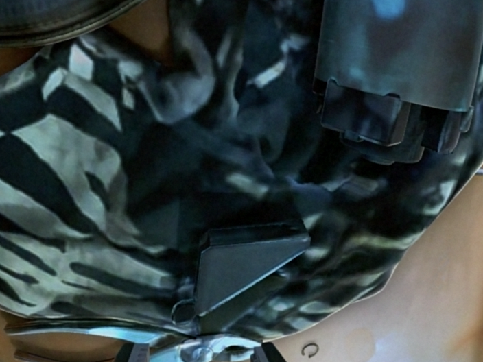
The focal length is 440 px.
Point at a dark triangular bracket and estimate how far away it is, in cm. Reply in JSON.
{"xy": [221, 274], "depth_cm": 20.3}
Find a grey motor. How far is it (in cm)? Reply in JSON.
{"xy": [373, 25], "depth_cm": 13.5}
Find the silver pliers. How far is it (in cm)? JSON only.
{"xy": [170, 343], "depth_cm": 24.0}
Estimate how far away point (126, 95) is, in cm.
20.1
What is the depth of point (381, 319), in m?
0.249
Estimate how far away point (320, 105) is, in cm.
18.5
